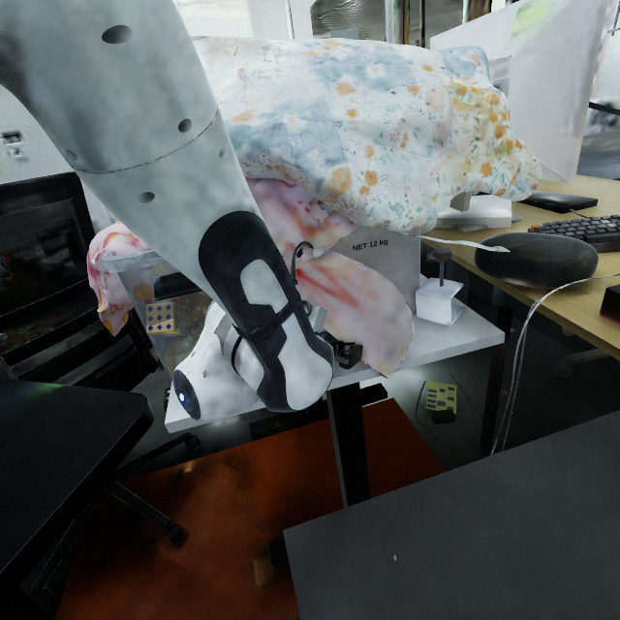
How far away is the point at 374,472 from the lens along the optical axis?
1.238 m

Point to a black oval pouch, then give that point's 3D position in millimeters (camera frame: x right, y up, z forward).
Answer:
(555, 265), at (428, 77, 617)

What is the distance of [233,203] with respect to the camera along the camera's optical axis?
10.10 inches

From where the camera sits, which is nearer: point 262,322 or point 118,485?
point 262,322

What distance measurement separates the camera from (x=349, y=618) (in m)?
0.294

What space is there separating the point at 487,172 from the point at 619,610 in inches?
20.43

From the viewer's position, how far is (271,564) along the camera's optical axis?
3.262 feet

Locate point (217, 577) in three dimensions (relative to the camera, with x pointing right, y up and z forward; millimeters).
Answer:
(-265, -768, 1016)

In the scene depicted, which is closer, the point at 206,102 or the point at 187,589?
the point at 206,102

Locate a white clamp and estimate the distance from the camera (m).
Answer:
(436, 290), 0.751 m

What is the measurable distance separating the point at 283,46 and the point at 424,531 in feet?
2.176

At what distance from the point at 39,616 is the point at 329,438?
1.025m

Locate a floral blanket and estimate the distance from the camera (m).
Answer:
[430,113], 0.511 m

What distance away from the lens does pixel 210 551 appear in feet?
3.549

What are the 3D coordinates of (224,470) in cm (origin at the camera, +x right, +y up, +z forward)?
(-32.2, -60.2, 133.2)

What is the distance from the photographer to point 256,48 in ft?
1.775

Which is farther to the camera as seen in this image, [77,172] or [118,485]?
[118,485]

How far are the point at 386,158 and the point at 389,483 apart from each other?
1.069m

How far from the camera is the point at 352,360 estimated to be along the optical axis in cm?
58.6

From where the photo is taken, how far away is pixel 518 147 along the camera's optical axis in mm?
547
